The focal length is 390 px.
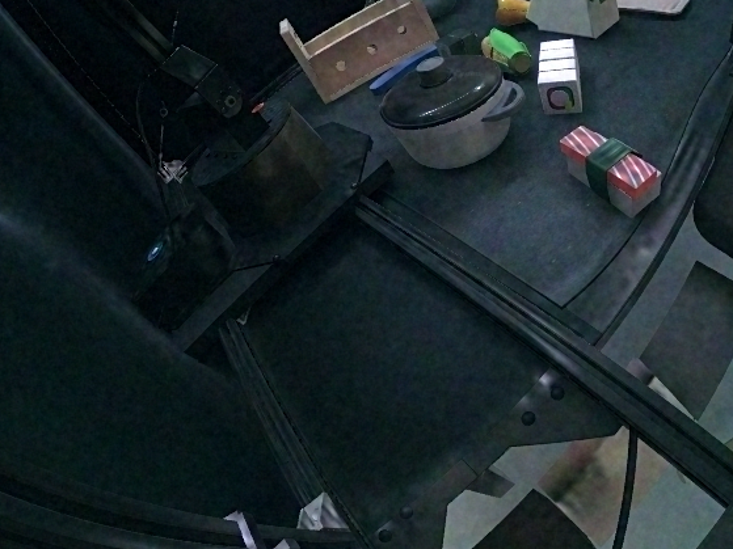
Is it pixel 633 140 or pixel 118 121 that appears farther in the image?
pixel 118 121

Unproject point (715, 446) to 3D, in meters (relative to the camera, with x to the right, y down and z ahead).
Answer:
(0.164, 0.083, 0.122)

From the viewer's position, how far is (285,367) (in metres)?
0.308

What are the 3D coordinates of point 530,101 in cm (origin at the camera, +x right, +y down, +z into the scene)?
(16.6, -17.5, 34.8)

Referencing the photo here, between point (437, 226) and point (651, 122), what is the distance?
8.52 inches

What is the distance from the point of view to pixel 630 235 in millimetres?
223

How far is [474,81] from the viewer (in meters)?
0.288

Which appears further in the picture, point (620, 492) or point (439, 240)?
point (620, 492)

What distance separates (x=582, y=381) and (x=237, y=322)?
294 mm

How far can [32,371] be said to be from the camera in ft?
0.371

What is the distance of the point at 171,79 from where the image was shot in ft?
0.887

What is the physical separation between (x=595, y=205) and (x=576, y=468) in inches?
13.19

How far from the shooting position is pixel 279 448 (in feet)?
0.795

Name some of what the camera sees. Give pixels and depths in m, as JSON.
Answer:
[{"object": "lidded pot", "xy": [441, 148], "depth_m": 0.315}, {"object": "toy vegetable", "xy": [501, 41], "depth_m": 0.362}, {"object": "wooden box", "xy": [349, 53], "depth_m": 0.512}, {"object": "pot lid", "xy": [455, 96], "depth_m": 0.287}]

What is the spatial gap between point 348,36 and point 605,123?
1.241 feet

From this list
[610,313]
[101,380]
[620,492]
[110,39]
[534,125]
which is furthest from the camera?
[110,39]

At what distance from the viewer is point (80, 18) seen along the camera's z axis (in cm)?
47.0

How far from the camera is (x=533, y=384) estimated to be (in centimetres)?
20.9
